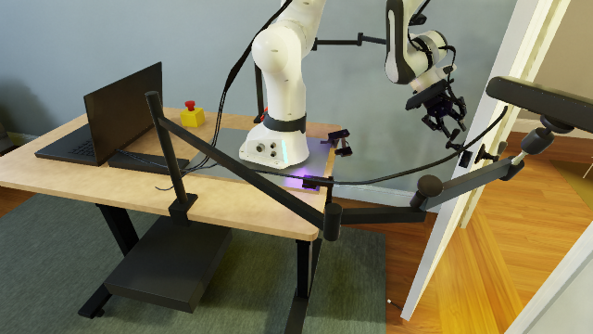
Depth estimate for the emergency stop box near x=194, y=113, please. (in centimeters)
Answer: 113 cm
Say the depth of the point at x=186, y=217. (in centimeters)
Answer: 78 cm
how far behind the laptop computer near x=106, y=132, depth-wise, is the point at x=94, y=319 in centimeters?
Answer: 46 cm
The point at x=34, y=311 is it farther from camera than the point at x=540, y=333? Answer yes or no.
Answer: yes
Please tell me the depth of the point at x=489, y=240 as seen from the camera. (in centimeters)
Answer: 177 cm
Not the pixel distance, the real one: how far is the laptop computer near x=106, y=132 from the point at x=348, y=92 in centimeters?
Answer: 121 cm
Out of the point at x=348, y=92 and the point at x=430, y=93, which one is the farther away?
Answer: the point at x=348, y=92
